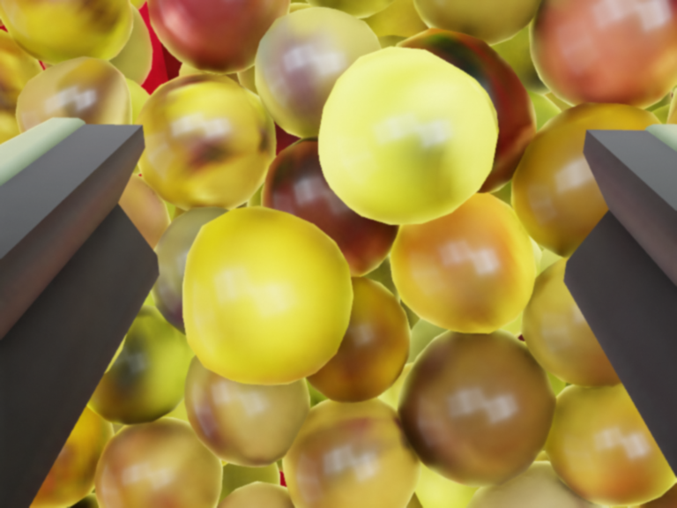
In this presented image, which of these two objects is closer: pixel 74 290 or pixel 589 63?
pixel 74 290

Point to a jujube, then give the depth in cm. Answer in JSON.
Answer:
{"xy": [406, 160], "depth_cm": 12.7}

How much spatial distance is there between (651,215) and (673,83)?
0.351 ft

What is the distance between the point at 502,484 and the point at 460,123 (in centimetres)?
8.9

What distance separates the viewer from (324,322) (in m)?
0.141

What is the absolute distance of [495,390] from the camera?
0.160 meters

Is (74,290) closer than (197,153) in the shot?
Yes

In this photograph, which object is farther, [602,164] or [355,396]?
[355,396]

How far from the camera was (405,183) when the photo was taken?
0.129 metres

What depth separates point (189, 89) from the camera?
6.74 inches

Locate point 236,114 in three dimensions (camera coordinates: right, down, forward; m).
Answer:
(-0.024, -0.033, 0.170)

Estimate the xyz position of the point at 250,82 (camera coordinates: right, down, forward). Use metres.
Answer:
(-0.023, -0.046, 0.192)

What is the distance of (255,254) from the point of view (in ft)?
0.452

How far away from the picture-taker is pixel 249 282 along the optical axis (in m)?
0.135

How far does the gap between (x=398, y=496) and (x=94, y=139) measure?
117mm

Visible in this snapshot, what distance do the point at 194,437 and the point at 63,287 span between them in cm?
11.5

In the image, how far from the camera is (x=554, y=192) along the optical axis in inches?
6.16

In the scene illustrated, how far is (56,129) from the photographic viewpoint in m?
0.086
